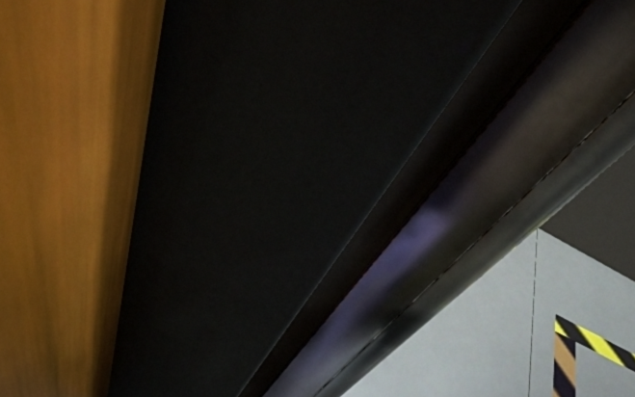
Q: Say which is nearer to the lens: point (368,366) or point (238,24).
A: point (238,24)
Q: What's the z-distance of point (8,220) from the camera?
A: about 18.7 centimetres
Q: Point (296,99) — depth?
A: about 25.5 centimetres
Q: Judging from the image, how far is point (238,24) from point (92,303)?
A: about 22.7 centimetres
